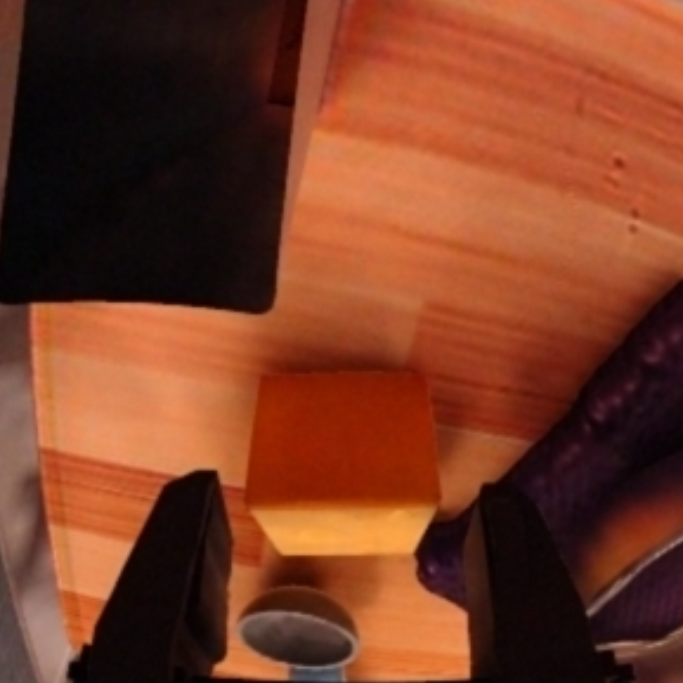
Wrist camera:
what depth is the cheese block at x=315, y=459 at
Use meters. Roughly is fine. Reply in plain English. The camera is separated from the cheese block at x=315, y=459 by 0.11 m.
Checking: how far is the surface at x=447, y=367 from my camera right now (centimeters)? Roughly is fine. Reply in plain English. In camera coordinates, the surface at x=447, y=367 has a depth of 13 cm.
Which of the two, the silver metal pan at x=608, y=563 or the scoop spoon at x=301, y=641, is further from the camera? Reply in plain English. In this photo, of the silver metal pan at x=608, y=563 and the scoop spoon at x=301, y=641, the more distant one is the scoop spoon.
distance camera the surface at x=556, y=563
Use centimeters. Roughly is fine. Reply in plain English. The camera sees the surface at x=556, y=563 at a depth of 9 cm.
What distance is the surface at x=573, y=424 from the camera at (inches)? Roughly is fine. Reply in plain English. The surface at x=573, y=424 appears at a camera distance of 5 in.
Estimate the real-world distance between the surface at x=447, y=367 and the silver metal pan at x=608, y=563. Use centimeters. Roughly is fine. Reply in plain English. The surface at x=447, y=367 and the silver metal pan at x=608, y=563 sit about 6 cm from each other.
